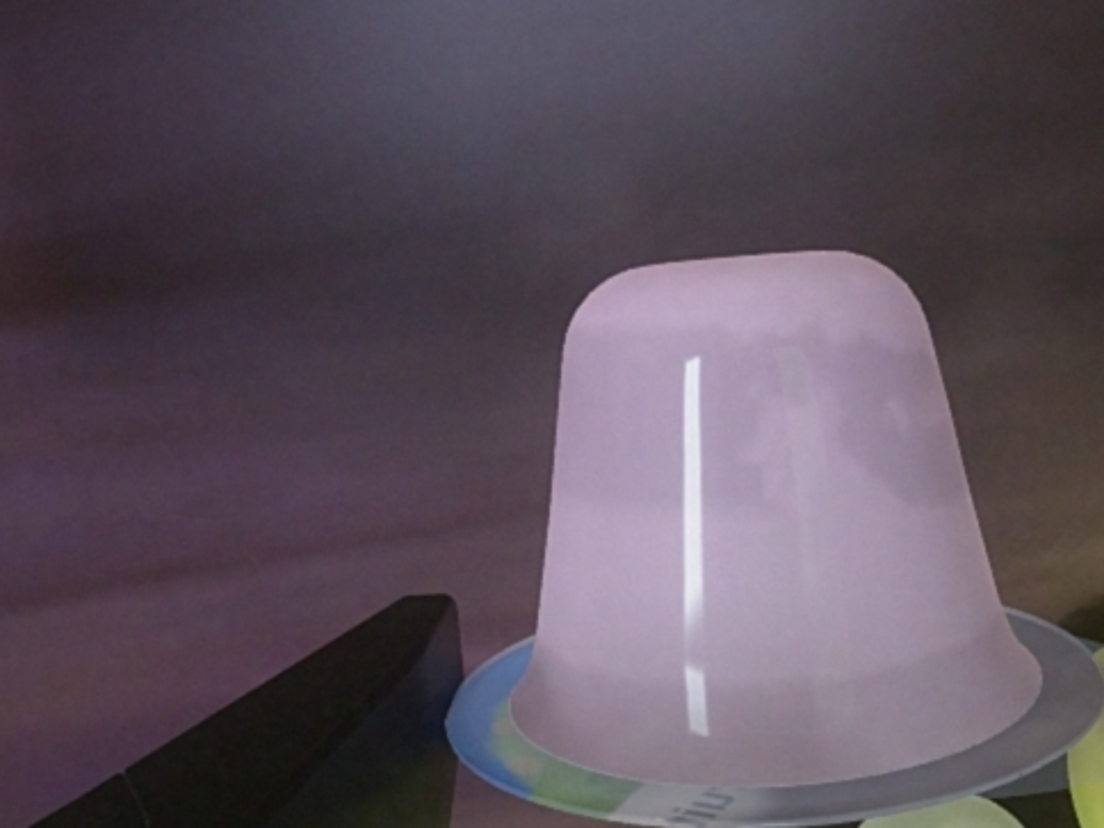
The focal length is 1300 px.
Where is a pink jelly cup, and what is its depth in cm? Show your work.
Location: (658, 680)
Edge pixels: (788, 253), (840, 823)
Size in the image = sqrt((840 - 788)^2 + (823 - 253)^2) = 572 px
True size: about 3.6 cm
Depth = focal length * true size / size in the image = 1300 * 3.6 / 572 = 8.2 cm
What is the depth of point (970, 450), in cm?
15.8
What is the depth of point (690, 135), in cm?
13.9
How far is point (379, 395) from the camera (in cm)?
15.4
